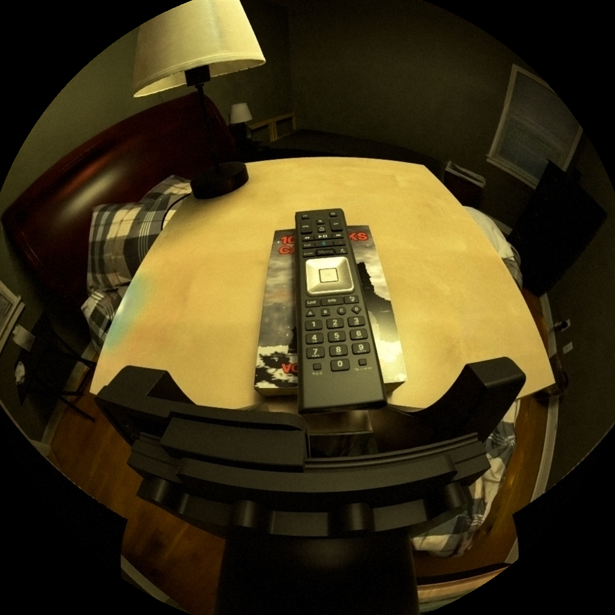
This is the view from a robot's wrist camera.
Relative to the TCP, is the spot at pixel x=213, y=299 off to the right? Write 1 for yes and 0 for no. 0
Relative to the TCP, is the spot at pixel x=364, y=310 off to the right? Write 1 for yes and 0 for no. 1
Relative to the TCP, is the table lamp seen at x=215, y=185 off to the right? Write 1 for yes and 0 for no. 0
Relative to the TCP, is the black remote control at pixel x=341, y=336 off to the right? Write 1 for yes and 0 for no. 1
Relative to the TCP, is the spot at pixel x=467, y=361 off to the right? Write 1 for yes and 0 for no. 1
